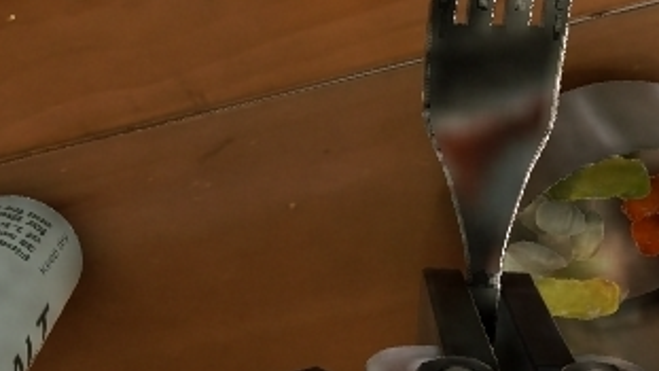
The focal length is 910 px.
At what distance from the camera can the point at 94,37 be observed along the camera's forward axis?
0.26m

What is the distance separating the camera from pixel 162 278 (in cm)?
29.3

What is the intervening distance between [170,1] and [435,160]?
91 millimetres

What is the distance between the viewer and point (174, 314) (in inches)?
11.75

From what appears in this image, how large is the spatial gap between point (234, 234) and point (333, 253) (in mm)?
32

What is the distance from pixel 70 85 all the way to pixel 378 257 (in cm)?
10.8

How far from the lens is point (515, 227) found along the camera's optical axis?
0.28 meters

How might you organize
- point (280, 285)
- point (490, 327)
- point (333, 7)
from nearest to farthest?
point (490, 327), point (333, 7), point (280, 285)

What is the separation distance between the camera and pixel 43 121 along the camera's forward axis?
274mm

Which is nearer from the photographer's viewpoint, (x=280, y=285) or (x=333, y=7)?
(x=333, y=7)

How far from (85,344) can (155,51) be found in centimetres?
10.5

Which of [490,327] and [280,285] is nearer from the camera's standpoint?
[490,327]

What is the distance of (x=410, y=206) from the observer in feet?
0.93

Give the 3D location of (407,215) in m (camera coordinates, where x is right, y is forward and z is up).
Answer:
(0.024, 0.283, -0.009)

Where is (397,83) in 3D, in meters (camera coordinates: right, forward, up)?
(0.020, 0.267, 0.030)

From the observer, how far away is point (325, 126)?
0.894ft

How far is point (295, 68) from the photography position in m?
0.27
